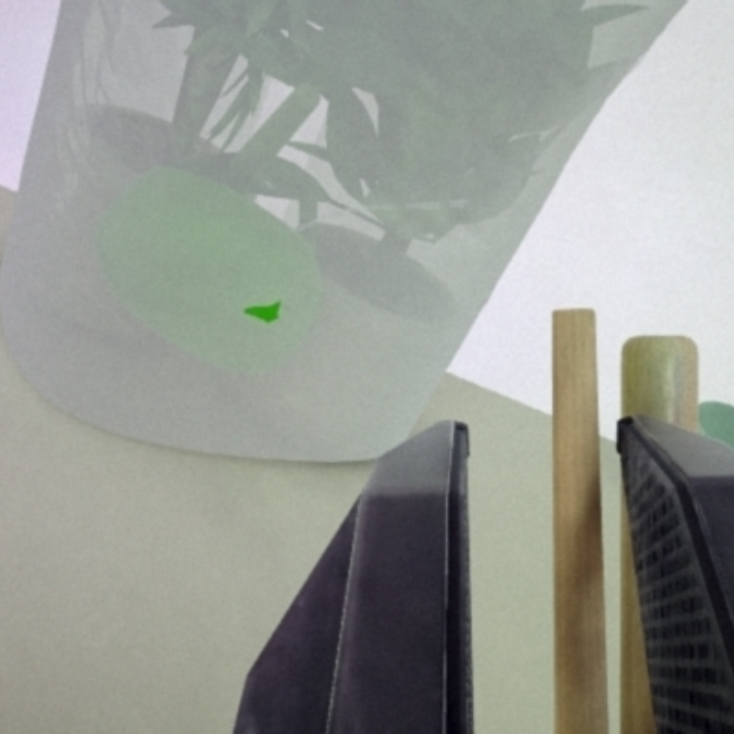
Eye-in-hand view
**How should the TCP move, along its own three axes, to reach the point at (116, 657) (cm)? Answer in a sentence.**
Move the gripper 12.3 cm to the left, 17.0 cm down and 14.2 cm forward.

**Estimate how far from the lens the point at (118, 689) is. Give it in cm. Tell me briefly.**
About 29.7 cm.

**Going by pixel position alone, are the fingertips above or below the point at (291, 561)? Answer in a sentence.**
In the picture, the fingertips are above the point at (291, 561).

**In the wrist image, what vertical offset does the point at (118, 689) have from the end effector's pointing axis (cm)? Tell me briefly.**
About 17.2 cm down.

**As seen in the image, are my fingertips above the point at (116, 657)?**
Yes.

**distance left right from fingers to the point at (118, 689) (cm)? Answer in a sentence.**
My estimate is 11.9 cm to the left.

